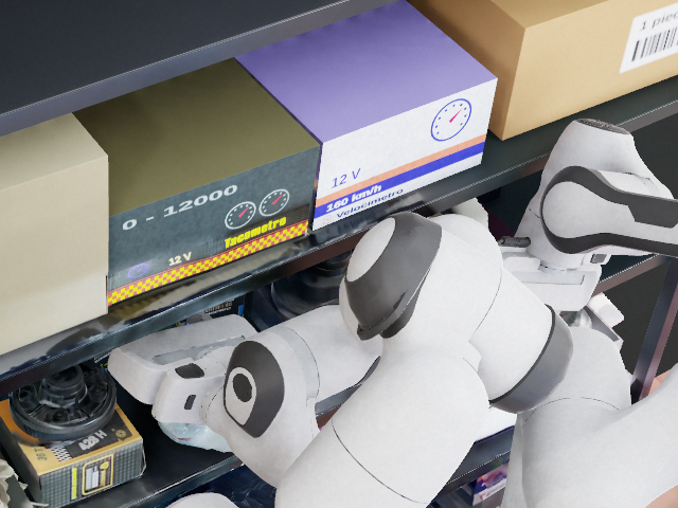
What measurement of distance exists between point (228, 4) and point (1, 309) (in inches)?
14.92

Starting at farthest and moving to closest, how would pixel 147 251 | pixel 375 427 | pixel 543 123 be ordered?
1. pixel 543 123
2. pixel 147 251
3. pixel 375 427

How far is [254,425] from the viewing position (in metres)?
1.740

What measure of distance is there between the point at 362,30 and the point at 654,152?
128.6cm

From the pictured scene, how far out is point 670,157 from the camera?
312.1cm

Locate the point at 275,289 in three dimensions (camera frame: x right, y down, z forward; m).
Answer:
(-0.081, 0.045, 2.064)

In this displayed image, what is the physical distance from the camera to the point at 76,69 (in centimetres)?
147.6

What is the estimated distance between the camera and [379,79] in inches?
72.96

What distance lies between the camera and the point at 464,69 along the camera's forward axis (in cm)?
188.5

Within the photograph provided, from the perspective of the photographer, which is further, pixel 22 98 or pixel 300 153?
pixel 300 153

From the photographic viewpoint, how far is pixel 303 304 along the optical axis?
2042mm

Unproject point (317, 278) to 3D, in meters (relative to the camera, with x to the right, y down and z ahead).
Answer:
(-0.027, 0.031, 2.040)

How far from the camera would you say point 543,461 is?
5.035 feet

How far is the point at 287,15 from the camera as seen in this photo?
157.2 cm

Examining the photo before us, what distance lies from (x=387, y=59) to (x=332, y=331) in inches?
13.44

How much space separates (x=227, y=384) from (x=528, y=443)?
35.4cm

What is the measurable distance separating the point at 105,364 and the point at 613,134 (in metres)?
0.696

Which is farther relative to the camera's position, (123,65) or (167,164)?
(167,164)

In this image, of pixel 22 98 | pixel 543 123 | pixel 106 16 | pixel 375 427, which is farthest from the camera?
pixel 543 123

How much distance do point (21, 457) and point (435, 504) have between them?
979mm

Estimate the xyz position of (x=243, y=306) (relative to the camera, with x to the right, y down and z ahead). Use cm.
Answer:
(-12.7, 6.9, 212.8)

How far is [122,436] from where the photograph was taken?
1.904m

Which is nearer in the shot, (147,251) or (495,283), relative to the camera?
(495,283)
